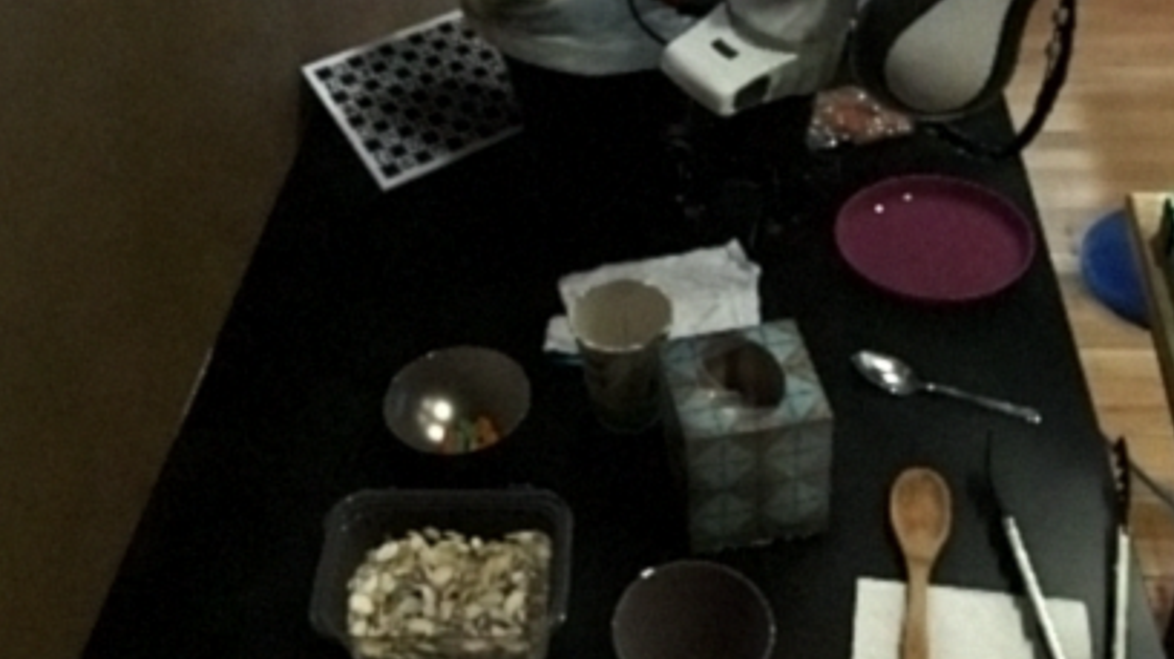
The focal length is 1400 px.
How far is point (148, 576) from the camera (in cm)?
112.1
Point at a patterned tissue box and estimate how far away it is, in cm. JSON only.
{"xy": [743, 453], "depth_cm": 103.6}
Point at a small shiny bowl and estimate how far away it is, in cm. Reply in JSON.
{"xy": [490, 389], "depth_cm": 123.1}
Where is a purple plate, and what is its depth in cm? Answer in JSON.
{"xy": [893, 234], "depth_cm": 139.2}
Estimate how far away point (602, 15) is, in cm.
129.4
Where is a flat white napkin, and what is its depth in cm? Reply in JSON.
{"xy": [976, 634], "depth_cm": 102.2}
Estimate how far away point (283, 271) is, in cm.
142.1
